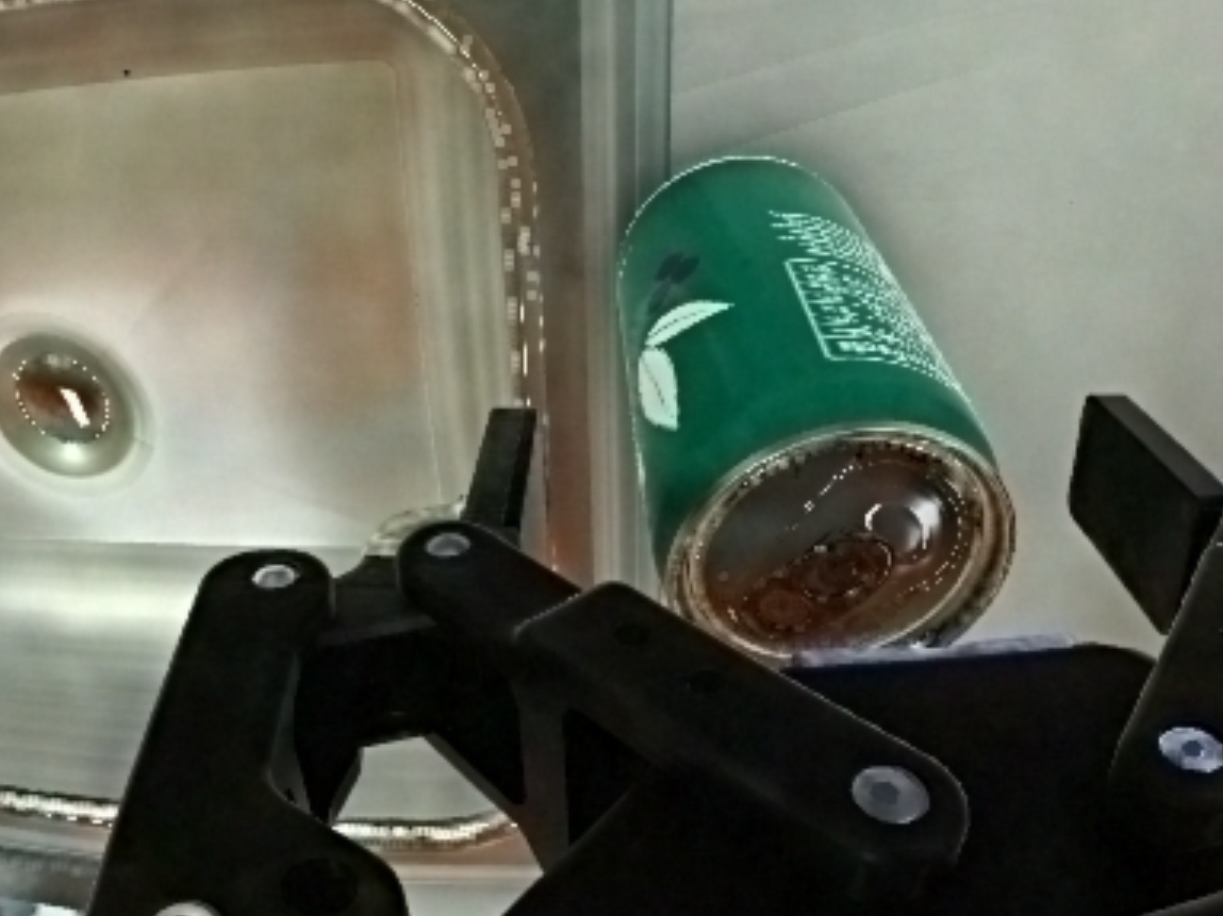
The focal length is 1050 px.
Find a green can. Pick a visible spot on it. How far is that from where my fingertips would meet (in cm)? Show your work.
Where the fingertips would meet: at (807, 422), depth ≈ 17.0 cm
Green can: at (838, 432), depth ≈ 13.8 cm
Ahead = object depth - fingertip depth = 13.8 - 17.0 = -3.2 cm
Right of the fingertips ≈ -0.1 cm
Down from the fingertips ≈ 0.0 cm
Total distance = sqrt(ahead^2 + right^2 + down^2) = sqrt((-3.2)^2 + (-0.1)^2 + 0.0^2) = 3.2 cm
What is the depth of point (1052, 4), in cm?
21.0
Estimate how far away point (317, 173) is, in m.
0.339
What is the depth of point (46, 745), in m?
0.375
